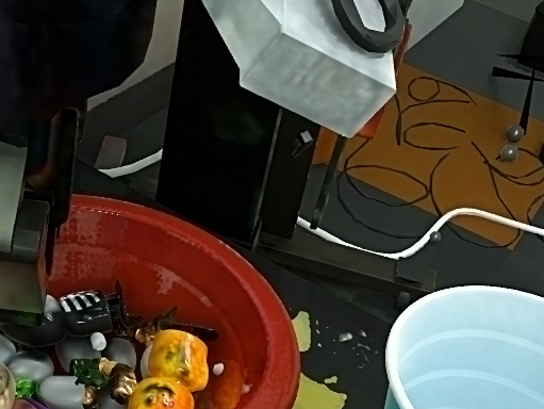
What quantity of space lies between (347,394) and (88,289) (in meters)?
0.131

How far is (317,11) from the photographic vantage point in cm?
25.5

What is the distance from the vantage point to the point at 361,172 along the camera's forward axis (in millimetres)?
2067

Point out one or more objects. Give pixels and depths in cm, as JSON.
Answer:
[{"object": "blue cup", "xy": [538, 382], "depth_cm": 35.0}]

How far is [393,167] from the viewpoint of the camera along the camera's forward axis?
6.916 feet

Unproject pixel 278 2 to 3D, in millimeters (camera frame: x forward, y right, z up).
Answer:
(249, 2, 51)

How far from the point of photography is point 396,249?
6.094 ft

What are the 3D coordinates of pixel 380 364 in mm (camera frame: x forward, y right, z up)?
(471, 53, -79)

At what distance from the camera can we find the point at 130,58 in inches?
11.69

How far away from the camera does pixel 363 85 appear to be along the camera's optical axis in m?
0.252

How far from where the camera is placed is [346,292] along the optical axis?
171.9 centimetres

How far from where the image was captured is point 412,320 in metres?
0.320

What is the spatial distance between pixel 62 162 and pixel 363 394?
0.650 ft
